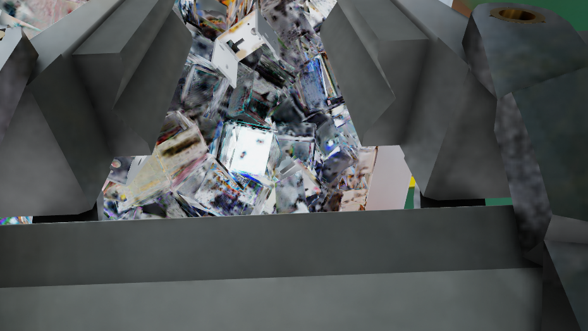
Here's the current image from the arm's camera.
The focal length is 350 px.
- To center the gripper on point (104, 219), go left or right?
A. left
B. right
- A
- Right or left: which way to slide the gripper toward point (285, 21)?
A. left
B. right
- B
- Does the TCP fall short of point (104, 219) after 3 cm along its heading?
A. No
B. Yes
- B
- How far must I push the gripper forward so the fingertips line up with point (285, 21)?
A. 3.9 cm
B. 6.7 cm
C. 2.2 cm
D. 11.7 cm
- D
